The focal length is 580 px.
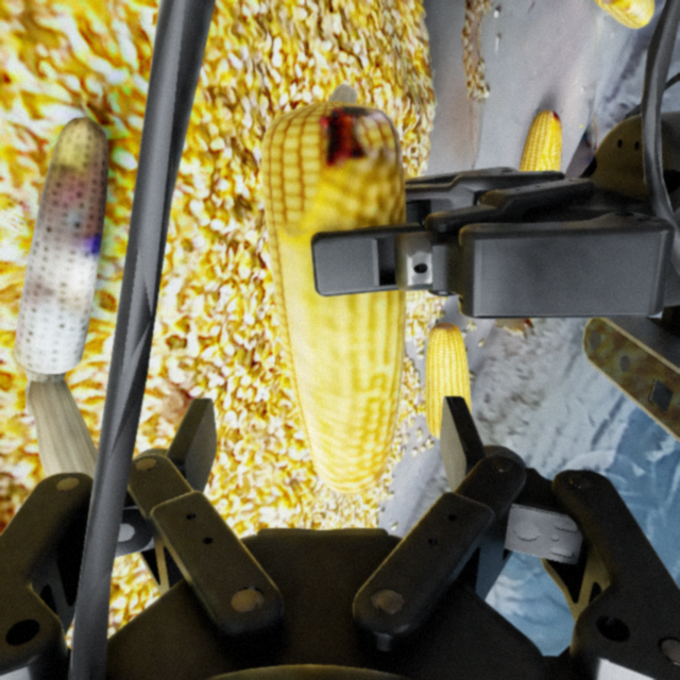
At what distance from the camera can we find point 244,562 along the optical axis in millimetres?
115

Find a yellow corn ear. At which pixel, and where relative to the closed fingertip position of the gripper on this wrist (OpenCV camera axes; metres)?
(538,145), offset (0.256, -0.272, 0.537)

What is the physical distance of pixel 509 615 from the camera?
26.07 inches

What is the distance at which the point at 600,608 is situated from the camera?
110mm

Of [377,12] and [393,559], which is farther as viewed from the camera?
[377,12]

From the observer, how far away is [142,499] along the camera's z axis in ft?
0.455

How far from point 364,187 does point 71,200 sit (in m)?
0.150

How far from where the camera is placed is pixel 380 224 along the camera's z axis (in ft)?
0.661

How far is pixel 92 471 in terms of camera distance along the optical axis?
0.292m

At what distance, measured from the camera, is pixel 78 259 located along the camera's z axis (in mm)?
276

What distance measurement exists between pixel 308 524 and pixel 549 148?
548 mm

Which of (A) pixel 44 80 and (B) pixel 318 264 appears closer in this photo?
(B) pixel 318 264

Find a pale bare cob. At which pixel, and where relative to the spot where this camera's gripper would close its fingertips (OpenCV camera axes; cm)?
(45, 293), offset (-13.6, -4.5, 7.0)

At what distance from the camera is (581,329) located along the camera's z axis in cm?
76.0

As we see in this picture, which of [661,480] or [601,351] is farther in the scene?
[661,480]

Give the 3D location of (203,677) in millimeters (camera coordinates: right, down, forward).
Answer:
(-23, 58, 100)

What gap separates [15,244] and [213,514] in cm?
22.0

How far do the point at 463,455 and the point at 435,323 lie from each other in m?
0.569

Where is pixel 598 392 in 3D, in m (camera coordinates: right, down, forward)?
(0.316, 0.064, 0.713)
